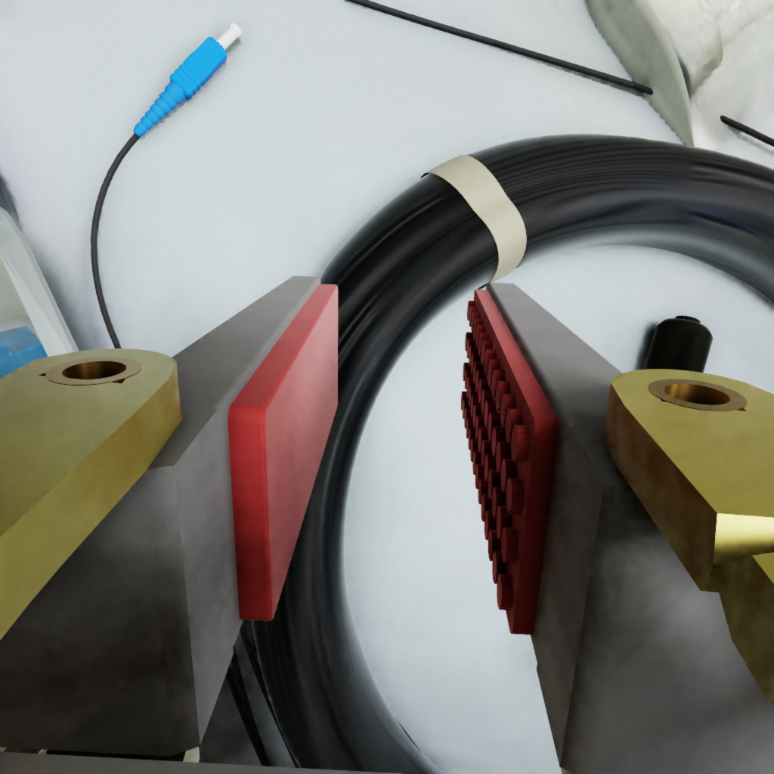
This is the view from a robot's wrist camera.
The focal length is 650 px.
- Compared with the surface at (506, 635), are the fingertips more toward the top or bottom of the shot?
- Top.
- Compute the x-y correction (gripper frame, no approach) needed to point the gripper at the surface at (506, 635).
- Right: 4 centimetres / down: 15 centimetres.
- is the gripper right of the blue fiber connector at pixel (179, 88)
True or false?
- True.
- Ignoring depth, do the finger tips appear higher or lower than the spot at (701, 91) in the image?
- Lower.
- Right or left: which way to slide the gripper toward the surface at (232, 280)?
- Left.
